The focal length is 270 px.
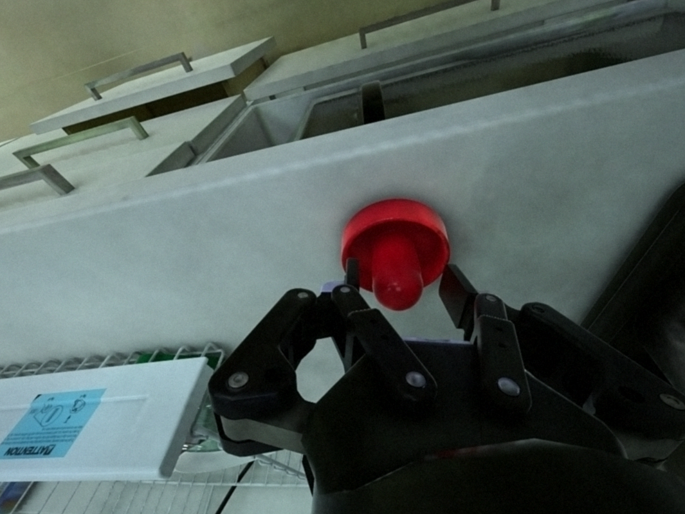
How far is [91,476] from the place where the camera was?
0.219m

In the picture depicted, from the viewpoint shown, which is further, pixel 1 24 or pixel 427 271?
pixel 1 24

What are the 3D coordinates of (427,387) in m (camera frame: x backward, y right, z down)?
(-0.068, 0.023, 0.034)

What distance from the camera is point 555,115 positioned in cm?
14.0

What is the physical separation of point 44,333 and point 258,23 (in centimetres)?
87.3

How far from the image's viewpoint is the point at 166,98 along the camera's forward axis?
823 millimetres

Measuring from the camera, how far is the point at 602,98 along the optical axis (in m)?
0.134

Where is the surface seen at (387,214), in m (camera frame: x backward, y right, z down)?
(-0.165, 0.028, -0.024)

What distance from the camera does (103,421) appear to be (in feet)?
0.827

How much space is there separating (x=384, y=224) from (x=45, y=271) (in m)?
0.296

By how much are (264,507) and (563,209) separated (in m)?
0.727

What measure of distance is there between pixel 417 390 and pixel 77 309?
36.6cm

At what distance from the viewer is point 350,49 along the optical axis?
553 millimetres

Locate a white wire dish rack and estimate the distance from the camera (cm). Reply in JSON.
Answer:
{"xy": [63, 409], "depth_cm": 27.6}

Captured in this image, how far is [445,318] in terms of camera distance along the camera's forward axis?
26.4cm

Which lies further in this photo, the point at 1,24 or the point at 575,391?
the point at 1,24

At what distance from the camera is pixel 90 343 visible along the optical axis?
1.117 ft

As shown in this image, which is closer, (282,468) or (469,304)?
(469,304)

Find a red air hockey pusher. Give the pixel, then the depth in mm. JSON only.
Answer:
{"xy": [393, 261], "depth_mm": 165}
